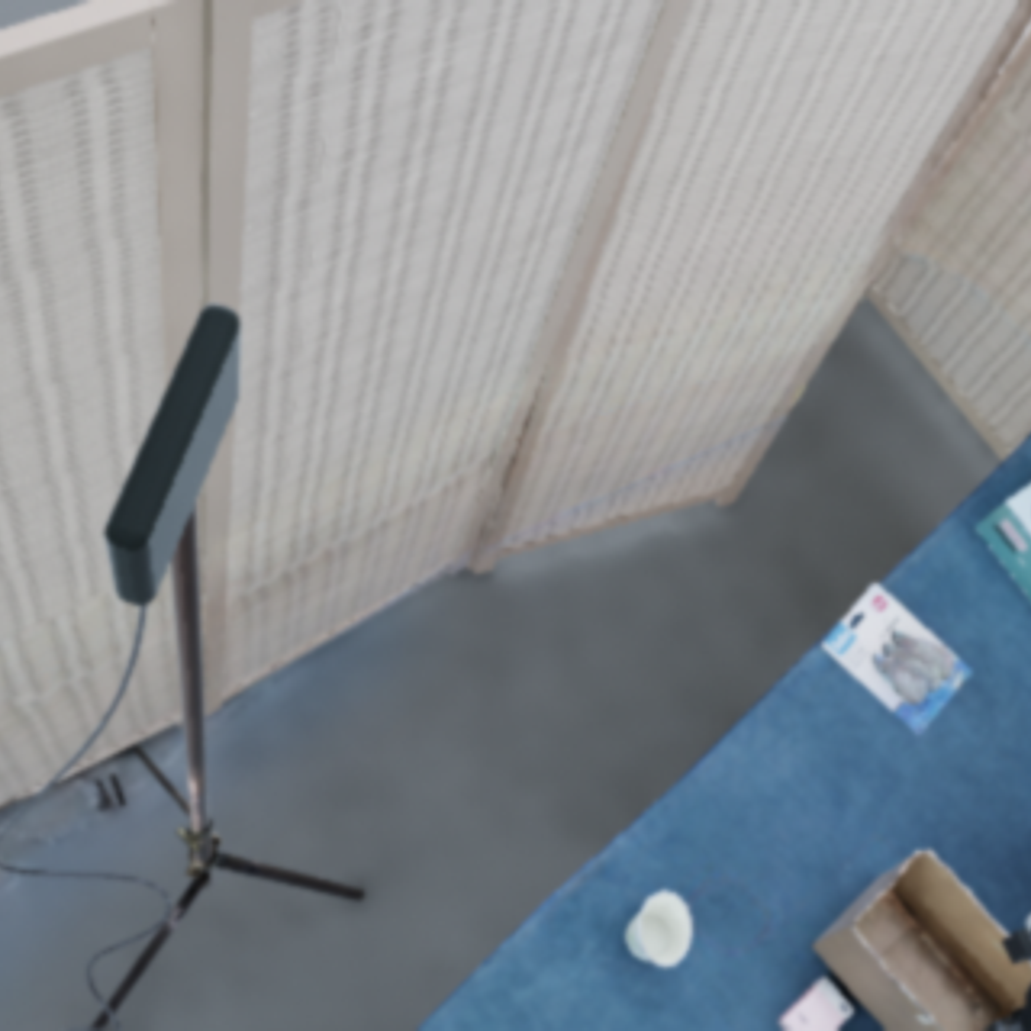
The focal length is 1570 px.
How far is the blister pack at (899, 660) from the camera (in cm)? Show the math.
True span ≈ 17.4 cm
Endpoints: (847, 613), (946, 703)
Apparent span = √((946 − 847)² + (703 − 613)²) = 134 px
Depth = focal length × true span ÷ apparent span = 1570 × 17.4 ÷ 134 = 203.9 cm
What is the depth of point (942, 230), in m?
2.841
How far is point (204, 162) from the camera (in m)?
1.150
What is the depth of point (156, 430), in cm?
87.9
